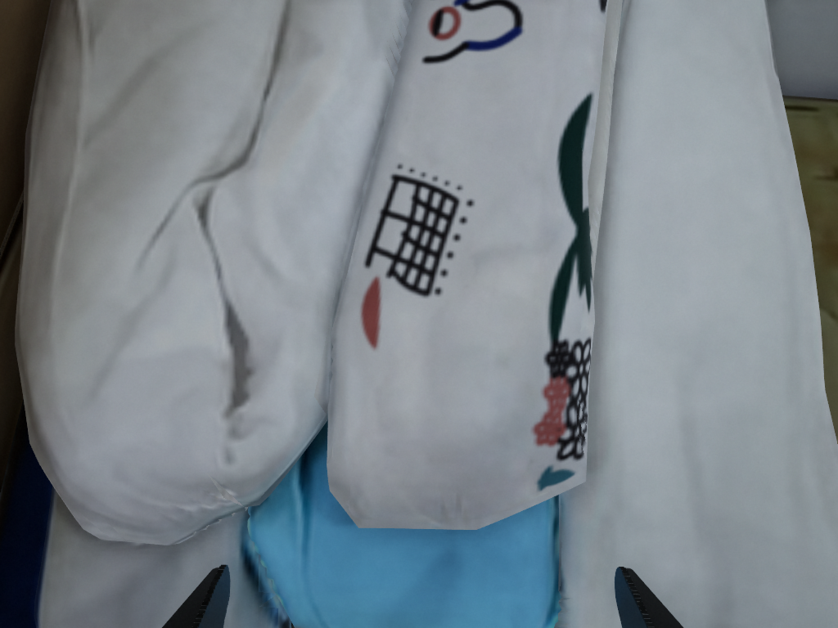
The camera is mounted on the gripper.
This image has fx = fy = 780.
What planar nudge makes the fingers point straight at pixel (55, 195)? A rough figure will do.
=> 0.09 meters to the left, then 0.05 meters up
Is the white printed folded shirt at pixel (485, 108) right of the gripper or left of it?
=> right
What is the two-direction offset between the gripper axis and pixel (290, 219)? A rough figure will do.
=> 0.03 meters to the left, then 0.05 meters up
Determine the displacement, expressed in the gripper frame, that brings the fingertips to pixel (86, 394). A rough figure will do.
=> 0.08 meters to the left, then 0.02 meters up, then 0.04 meters forward
